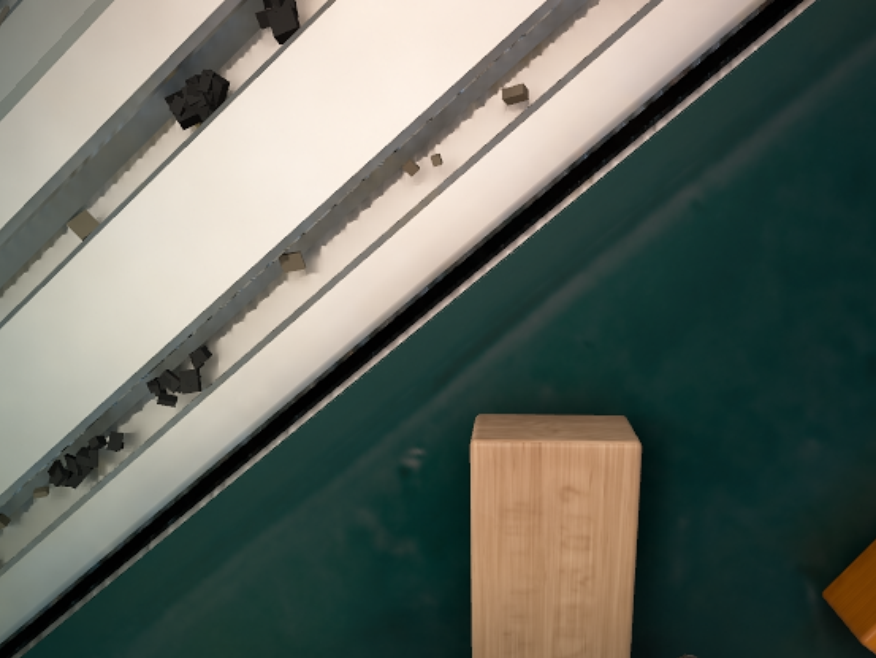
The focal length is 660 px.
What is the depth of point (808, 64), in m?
0.09
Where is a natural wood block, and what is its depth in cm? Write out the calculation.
Position in the image: (525, 543)
Edges: (472, 587), (633, 587)
Size in the image = 633 - 472 = 161 px
Real size ≈ 2.4 cm
Distance = focal length × real size / size in the image = 660 × 2.4 / 161 = 9.8 cm
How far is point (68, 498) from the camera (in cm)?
12.5
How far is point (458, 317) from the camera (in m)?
0.10
